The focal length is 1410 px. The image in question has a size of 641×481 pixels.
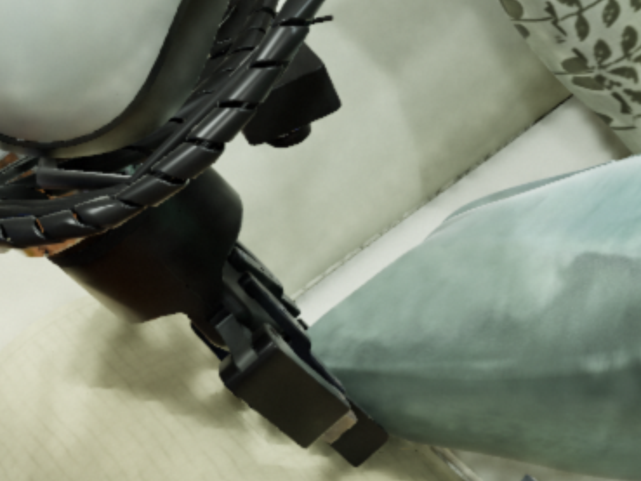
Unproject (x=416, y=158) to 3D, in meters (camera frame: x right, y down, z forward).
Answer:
(0.069, -0.059, 1.021)

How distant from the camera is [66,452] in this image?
26.62 inches

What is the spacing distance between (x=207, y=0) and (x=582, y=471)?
34.4 centimetres

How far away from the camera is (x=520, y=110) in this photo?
1077 mm

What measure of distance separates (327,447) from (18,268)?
219 mm

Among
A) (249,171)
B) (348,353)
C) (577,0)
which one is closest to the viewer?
(348,353)

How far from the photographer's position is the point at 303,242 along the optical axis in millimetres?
987

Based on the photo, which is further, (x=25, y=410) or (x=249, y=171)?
(x=249, y=171)

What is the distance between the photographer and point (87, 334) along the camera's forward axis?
720 mm

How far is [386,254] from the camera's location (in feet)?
3.37

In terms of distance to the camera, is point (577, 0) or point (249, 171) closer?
point (577, 0)

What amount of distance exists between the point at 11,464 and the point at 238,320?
17.4 cm

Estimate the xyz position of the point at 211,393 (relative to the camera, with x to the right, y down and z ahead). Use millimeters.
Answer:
(-53, 74, 685)

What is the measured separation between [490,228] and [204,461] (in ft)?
0.57

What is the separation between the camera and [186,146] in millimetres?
372

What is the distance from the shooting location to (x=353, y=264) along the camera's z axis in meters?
1.03

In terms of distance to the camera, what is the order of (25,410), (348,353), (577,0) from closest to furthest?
1. (348,353)
2. (25,410)
3. (577,0)

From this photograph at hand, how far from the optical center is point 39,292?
0.75 m

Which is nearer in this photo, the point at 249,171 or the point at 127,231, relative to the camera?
the point at 127,231

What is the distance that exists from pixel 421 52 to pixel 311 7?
625 millimetres

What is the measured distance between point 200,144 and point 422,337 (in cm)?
27.7

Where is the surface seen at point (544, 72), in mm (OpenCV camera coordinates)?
(170, -128, 1074)

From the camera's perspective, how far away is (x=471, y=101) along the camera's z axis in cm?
103.3
